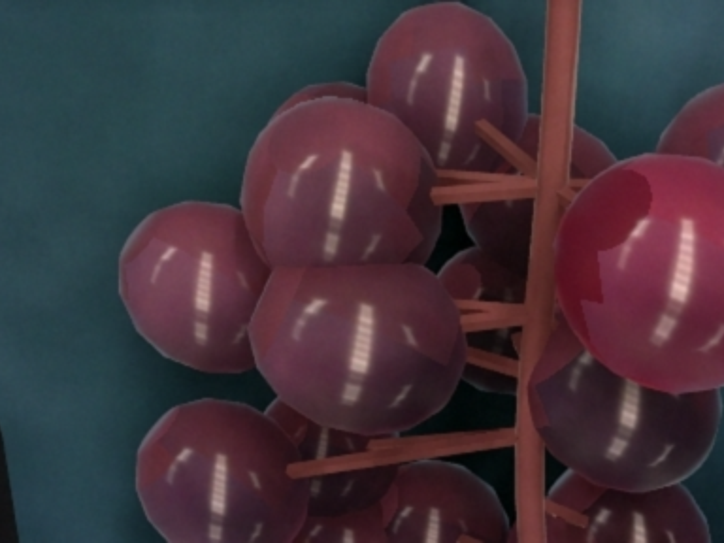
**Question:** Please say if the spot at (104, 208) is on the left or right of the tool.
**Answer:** left

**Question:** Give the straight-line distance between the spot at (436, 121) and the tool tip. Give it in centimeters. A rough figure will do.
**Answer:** 3

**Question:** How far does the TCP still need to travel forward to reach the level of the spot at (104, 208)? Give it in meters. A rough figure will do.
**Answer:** 0.03

